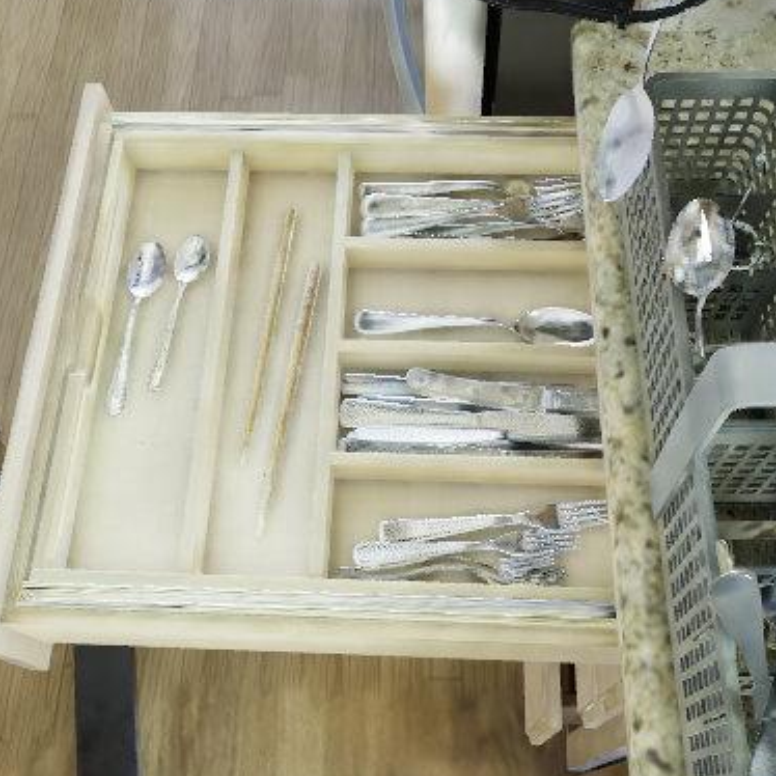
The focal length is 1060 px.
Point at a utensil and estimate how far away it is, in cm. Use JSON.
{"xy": [374, 204], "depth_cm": 94.9}
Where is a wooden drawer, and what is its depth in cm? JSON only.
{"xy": [65, 546], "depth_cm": 81.4}
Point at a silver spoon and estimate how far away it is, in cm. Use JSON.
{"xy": [631, 142], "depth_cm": 64.1}
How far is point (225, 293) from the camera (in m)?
0.882
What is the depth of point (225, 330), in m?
0.882
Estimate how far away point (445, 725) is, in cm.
147.6
